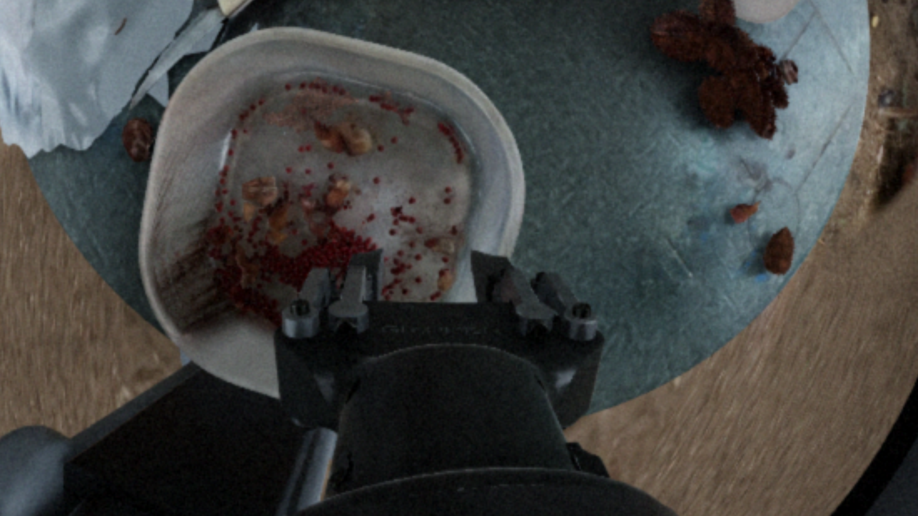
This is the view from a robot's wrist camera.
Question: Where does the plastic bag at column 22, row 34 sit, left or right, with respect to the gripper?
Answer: left

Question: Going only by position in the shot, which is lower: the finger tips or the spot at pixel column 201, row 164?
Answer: the finger tips

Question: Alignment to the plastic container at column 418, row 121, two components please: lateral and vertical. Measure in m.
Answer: left: 0.003, then up: 0.064

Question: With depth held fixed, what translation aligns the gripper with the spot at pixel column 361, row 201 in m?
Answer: left: 0.042, then up: 0.010

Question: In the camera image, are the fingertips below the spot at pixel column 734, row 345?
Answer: no

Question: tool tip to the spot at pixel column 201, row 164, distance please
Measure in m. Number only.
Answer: 0.167

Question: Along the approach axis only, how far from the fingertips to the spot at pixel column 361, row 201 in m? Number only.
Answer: 0.085

